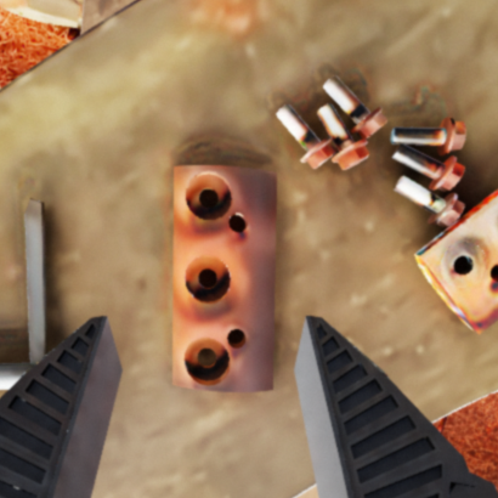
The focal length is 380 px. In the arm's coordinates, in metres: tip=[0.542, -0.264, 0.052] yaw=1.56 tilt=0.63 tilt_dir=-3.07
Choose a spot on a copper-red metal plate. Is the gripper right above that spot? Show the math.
Copper-red metal plate: at (253, 296)
Spot straight below the gripper: (210, 326)
Error right in the picture ≈ 0.015 m
Error up in the picture ≈ 0.010 m
Picture right, in the arm's axes = (cos(yaw), sin(yaw)) = (cos(1.56), sin(1.56)) = (0.011, 1.000)
Picture up, in the arm's axes = (-sin(yaw), cos(yaw)) = (-1.000, 0.011)
Move = error right × picture right + error up × picture up = 0.015 × (0.011, 1.000) + 0.010 × (-1.000, 0.011) = (-0.010, 0.015) m
Target = tip + move = (0.542, -0.264) + (-0.010, 0.015) = (0.532, -0.249) m
Distance to move = √((-0.010)² + 0.015²) = 0.018 m
Lined up (within 0.02 m)? 0.018 < 0.02, so yes
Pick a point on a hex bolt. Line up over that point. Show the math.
Hex bolt: at (452, 136)
Spot straight below the gripper: (210, 326)
Error right in the picture ≈ 0.076 m
Error up in the picture ≈ 0.062 m
Picture right, in the arm's axes = (cos(yaw), sin(yaw)) = (cos(1.56), sin(1.56)) = (0.011, 1.000)
Picture up, in the arm's axes = (-sin(yaw), cos(yaw)) = (-1.000, 0.011)
Move = error right × picture right + error up × picture up = 0.076 × (0.011, 1.000) + 0.062 × (-1.000, 0.011) = (-0.061, 0.077) m
Target = tip + move = (0.542, -0.264) + (-0.061, 0.077) = (0.481, -0.187) m
Distance to move = √((-0.061)² + 0.077²) = 0.098 m
Lined up before the move (within 0.02 m)? 0.098 ≥ 0.02, so no
